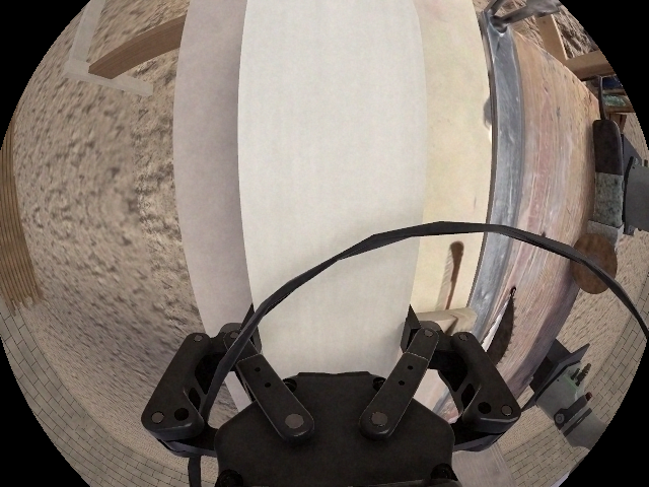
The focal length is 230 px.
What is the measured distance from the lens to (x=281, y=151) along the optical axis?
9.0 centimetres

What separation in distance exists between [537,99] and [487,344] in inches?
14.00

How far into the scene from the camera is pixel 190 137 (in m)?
0.146

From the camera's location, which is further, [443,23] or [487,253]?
[487,253]

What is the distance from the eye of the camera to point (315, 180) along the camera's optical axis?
9.4cm

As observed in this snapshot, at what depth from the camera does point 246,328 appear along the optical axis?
0.078 m

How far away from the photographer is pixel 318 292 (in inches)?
4.39

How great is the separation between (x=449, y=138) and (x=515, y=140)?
0.128 metres

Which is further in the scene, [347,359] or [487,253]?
[487,253]

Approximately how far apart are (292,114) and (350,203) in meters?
0.045

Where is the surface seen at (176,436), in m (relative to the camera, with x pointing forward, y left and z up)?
(0.049, 0.051, -0.067)

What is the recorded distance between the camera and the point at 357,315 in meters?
0.116

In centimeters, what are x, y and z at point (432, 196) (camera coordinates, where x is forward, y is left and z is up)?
(15.9, -8.1, 3.5)

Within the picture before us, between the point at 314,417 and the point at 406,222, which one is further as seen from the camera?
the point at 406,222

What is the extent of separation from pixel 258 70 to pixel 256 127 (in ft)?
0.089

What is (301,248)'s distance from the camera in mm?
104

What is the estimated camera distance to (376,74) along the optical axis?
0.079 m
